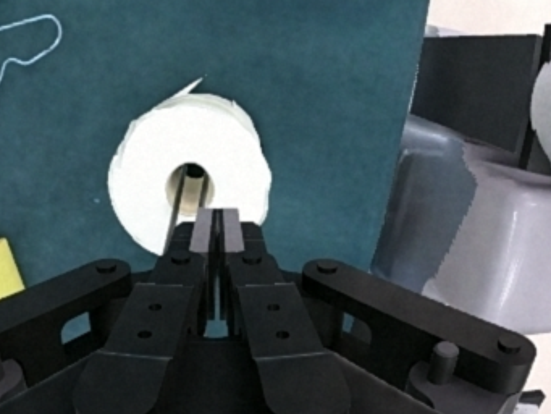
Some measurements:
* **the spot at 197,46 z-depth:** 42.6 cm.
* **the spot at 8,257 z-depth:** 46.4 cm.
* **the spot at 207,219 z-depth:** 14.5 cm.
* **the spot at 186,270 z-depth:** 11.1 cm.
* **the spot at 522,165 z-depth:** 49.7 cm.
